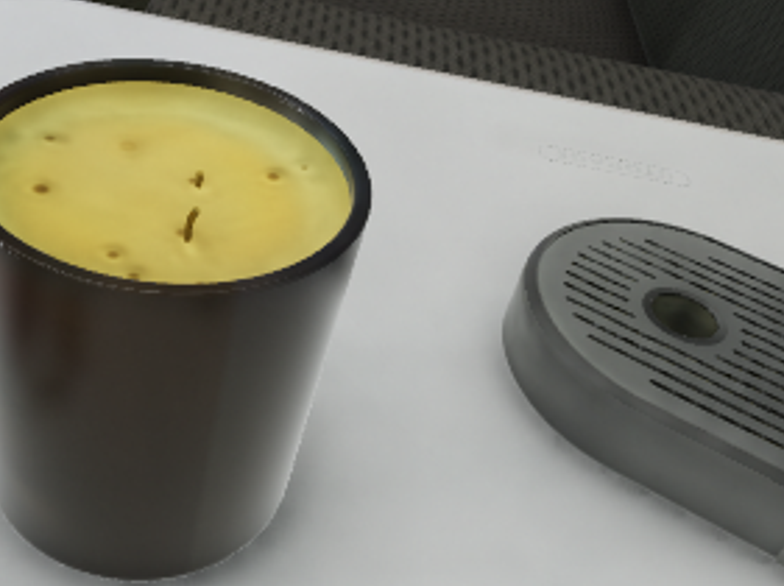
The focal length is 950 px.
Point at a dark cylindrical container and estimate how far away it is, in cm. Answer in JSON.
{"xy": [107, 442], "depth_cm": 20.0}
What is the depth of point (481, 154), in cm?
42.3
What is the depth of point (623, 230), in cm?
34.0
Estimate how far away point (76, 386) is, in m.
0.190
